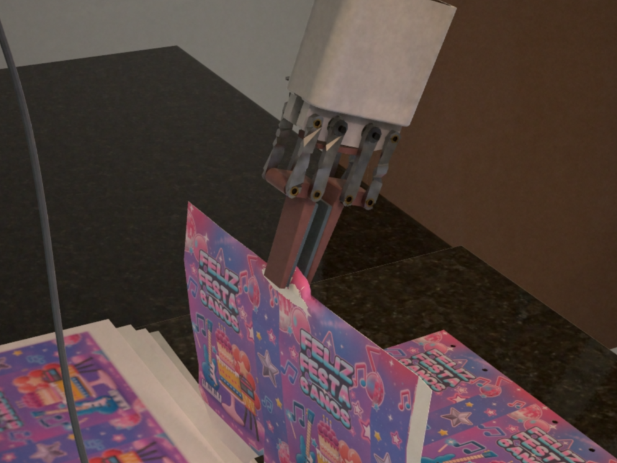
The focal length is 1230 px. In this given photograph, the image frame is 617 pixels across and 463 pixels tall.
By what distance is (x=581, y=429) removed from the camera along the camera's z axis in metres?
1.070

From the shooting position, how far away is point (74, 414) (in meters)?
0.609

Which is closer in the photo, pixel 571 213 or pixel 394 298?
pixel 394 298

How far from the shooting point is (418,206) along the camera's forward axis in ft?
8.029

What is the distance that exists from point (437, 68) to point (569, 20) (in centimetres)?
31.6

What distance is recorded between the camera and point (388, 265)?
131.6 cm

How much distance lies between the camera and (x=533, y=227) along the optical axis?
103.96 inches

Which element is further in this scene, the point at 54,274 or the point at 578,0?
the point at 578,0

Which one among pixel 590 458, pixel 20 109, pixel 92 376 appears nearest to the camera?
pixel 20 109

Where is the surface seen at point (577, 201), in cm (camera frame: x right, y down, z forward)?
(58.3, -6.5, 267.6)

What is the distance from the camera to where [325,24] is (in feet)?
2.429

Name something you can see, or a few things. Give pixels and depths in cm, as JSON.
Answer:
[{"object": "dark grey cord", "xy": [79, 444], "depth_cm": 60.9}, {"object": "printed sheet", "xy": [259, 376], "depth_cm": 88.8}]

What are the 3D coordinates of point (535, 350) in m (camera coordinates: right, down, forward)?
(0.217, 0.114, 1.178)

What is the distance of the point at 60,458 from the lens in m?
0.989

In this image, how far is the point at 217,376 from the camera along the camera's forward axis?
0.963 meters

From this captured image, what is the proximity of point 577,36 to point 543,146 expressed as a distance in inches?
9.27

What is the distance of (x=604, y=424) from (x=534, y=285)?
5.452ft

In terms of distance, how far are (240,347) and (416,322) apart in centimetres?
35.1
